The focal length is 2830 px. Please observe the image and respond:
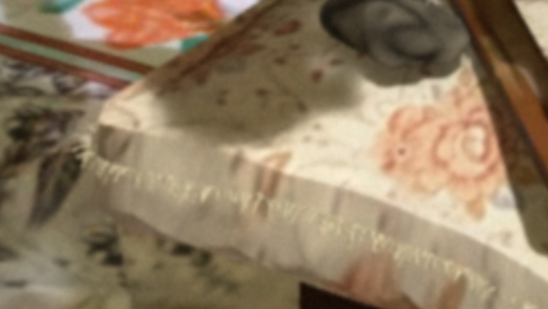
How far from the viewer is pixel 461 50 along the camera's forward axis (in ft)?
5.904

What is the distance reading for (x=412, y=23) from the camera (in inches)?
70.72

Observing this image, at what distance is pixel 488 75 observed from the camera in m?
1.779

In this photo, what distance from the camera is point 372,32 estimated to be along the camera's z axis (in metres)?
1.793

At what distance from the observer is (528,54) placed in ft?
5.835

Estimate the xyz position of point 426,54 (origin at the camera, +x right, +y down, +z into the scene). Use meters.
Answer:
(0.096, -0.063, 1.789)

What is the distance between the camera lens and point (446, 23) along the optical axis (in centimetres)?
180.1

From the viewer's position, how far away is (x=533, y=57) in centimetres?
177.7

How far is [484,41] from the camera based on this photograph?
1791 millimetres

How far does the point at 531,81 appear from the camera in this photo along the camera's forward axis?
1.754 meters

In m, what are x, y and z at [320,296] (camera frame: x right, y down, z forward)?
(0.032, 0.097, 1.933)
